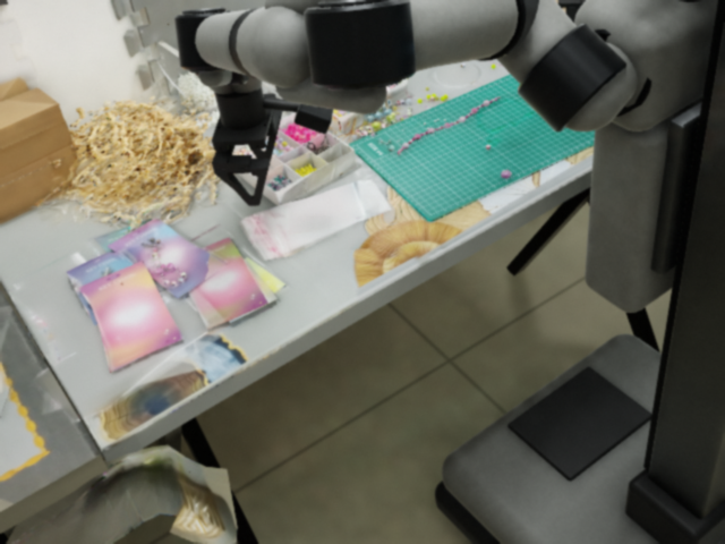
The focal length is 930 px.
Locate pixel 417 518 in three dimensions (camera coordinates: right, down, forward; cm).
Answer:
(10.2, 45.7, 172.6)

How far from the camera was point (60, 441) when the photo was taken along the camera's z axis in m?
1.01

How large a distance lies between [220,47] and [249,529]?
0.94m

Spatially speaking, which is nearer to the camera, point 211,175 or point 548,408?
point 211,175

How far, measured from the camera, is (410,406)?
1.92 meters

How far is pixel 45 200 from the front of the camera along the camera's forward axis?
131.9 cm

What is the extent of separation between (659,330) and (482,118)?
2.807 ft

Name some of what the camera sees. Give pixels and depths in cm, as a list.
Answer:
- pink keychain packet (126, 314): 113.9 cm
- green cutting mat (452, 184): 125.8 cm
- purple keychain packet (186, 270): 119.0 cm

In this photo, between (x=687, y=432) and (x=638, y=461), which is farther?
(x=638, y=461)

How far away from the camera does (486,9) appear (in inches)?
33.04

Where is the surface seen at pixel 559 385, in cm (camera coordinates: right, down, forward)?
(35.0, 20.3, 165.8)

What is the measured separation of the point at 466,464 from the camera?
1559mm

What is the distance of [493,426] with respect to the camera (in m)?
1.61

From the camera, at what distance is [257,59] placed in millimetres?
788

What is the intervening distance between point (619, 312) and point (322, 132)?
113.5cm

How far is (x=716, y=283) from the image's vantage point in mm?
1074

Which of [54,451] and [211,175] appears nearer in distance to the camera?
[54,451]

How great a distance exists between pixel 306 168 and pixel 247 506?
77.7 cm
